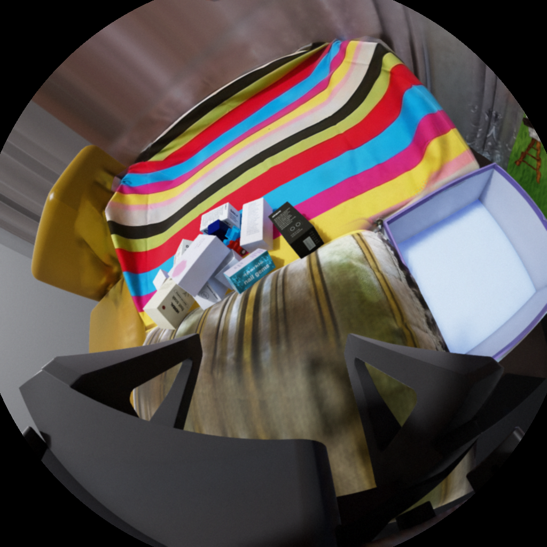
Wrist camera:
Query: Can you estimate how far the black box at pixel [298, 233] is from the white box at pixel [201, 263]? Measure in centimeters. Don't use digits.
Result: fourteen centimetres
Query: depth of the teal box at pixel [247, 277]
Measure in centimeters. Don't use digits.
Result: twenty-eight centimetres
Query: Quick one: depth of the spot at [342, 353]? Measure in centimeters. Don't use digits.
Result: fifteen centimetres
